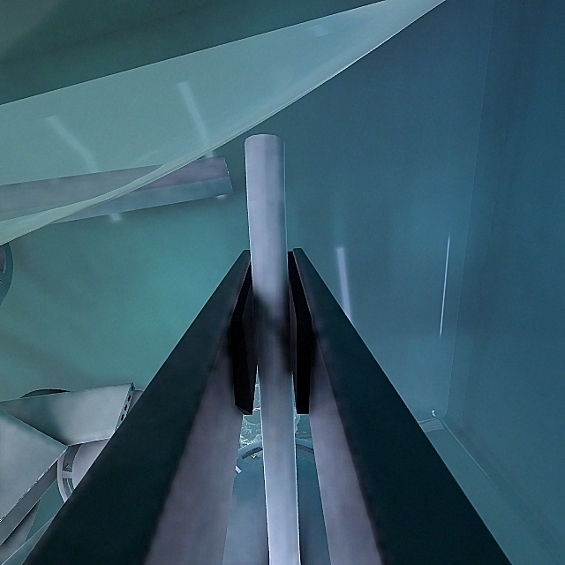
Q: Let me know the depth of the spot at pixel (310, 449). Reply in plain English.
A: It's roughly 144 mm from the lens.
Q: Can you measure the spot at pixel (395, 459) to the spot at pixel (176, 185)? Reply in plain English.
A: They're about 121 mm apart.
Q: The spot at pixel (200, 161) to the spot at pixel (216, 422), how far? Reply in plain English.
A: Best guess: 106 mm.
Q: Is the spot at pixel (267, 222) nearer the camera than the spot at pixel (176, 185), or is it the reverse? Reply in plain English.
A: The spot at pixel (267, 222), I think.
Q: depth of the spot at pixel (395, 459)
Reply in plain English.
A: The depth is 19 mm.
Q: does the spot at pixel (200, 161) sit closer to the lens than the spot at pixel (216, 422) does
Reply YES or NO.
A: NO
